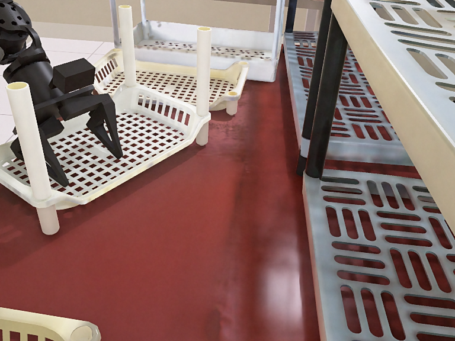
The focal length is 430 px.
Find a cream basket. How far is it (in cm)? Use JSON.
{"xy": [175, 71], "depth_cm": 92.9}
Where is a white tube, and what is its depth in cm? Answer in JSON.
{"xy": [17, 102], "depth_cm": 40.1}
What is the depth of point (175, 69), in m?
0.928
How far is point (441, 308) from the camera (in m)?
0.395
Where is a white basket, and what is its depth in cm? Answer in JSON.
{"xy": [125, 96], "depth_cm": 73.1}
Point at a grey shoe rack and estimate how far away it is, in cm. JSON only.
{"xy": [390, 82], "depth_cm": 24.1}
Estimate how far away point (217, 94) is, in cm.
85.1
